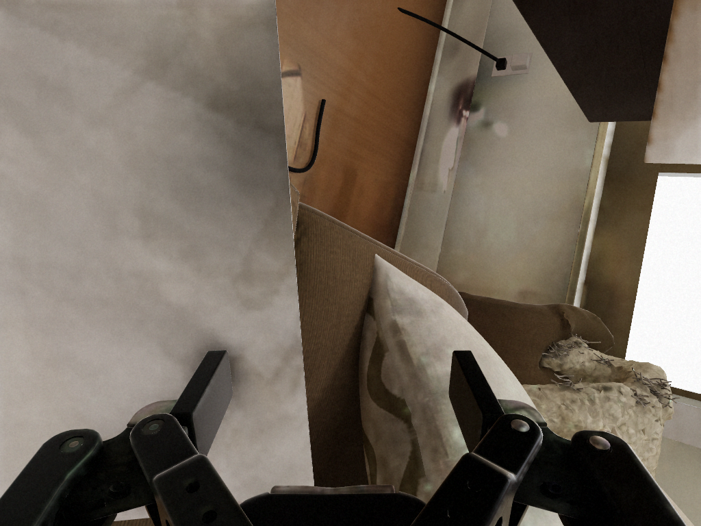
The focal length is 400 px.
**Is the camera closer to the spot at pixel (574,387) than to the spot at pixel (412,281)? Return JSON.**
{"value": false}

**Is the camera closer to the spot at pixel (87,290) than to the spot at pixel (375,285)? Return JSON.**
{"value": true}

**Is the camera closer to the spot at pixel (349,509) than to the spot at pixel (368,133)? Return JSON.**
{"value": true}

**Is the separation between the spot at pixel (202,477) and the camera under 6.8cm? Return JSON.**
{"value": false}

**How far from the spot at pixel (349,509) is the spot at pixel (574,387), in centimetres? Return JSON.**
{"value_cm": 73}

